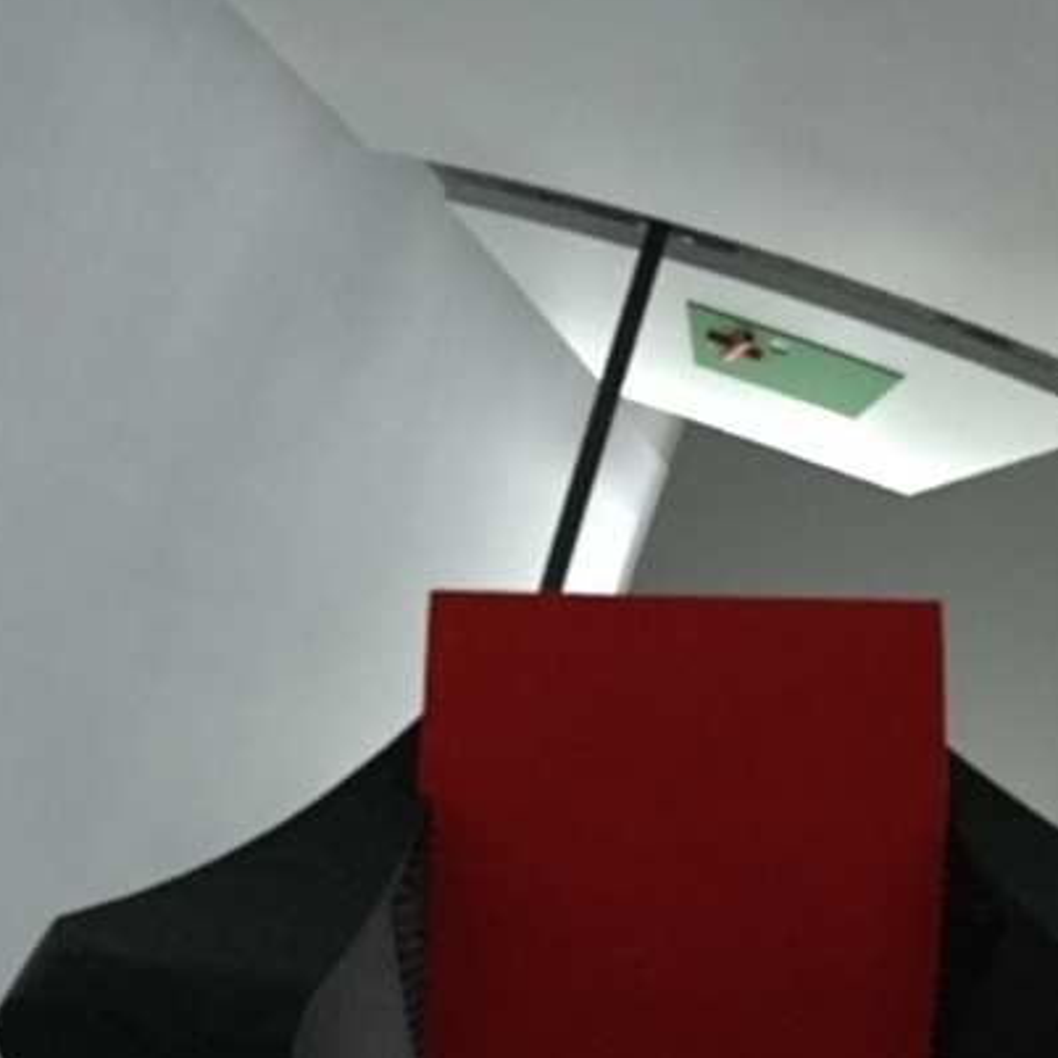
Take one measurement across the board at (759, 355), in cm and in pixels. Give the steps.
True size ≈ 21.0 cm
Edge pixels: (689, 331), (881, 397)
Size in pixels = √((881 - 689)² + (397 - 331)²) = 203 px
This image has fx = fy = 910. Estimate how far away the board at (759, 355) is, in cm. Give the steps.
Depth = focal length · true size / size in pixels = 910 · 21.0 / 203 = 94.1 cm
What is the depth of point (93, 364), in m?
0.434
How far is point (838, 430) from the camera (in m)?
1.231
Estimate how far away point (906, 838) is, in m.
0.079
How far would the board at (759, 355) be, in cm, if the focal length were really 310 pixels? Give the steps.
Depth = focal length · true size / size in pixels = 310 · 21.0 / 203 = 32.1 cm
